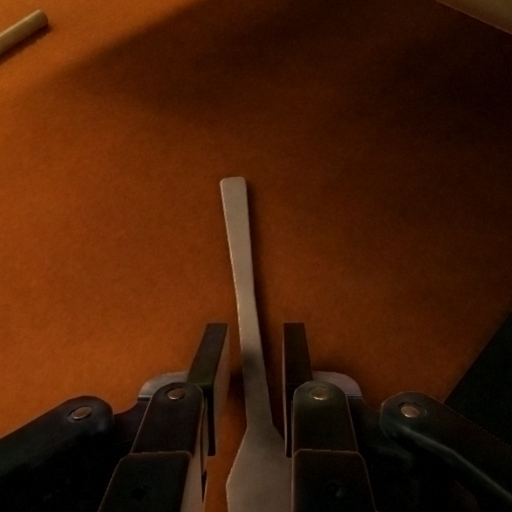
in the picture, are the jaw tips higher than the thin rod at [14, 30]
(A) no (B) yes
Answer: A
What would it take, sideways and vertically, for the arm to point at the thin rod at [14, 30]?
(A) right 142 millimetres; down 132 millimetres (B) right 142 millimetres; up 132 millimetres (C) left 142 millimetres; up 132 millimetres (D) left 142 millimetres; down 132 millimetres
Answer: C
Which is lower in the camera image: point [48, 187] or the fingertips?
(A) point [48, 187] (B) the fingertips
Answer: B
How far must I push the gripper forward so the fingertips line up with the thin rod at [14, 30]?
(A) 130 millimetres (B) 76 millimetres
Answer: A
